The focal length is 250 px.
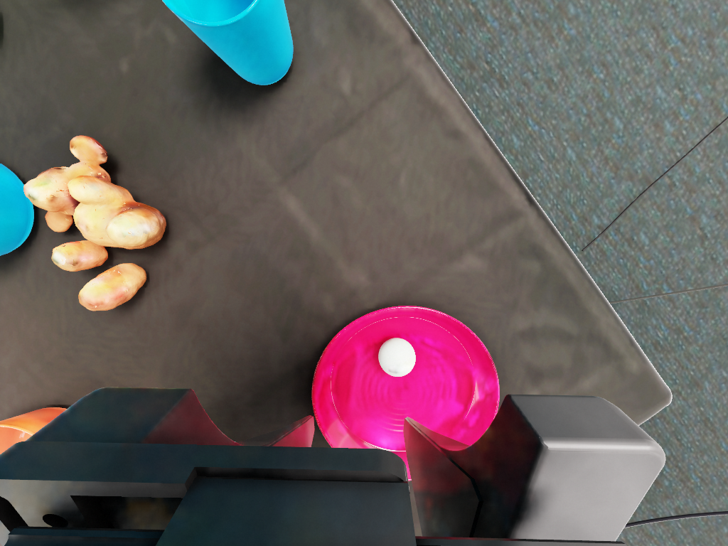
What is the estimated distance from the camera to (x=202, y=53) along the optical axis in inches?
9.19

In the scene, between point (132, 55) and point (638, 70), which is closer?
point (132, 55)

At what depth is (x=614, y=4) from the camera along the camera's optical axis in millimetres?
714

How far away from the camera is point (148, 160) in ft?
0.808

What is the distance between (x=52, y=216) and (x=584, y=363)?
0.547 meters

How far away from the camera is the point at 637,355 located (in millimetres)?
264

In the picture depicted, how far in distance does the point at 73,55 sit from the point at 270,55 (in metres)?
0.208

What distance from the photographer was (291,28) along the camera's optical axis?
23.0 cm

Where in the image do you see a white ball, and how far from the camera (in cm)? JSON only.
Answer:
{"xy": [394, 360], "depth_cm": 22.8}

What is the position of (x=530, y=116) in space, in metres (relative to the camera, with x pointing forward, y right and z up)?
(0.755, 0.500, 0.470)

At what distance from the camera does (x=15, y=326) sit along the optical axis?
0.886 ft

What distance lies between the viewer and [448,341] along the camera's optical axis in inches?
10.29

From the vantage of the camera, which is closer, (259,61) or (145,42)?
(259,61)

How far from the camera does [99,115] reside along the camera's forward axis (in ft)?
0.793

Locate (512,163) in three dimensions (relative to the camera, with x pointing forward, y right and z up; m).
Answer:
(0.772, 0.457, 0.336)

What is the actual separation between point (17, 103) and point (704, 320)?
1600mm

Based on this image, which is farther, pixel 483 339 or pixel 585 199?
pixel 585 199

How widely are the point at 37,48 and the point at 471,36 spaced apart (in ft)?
3.039
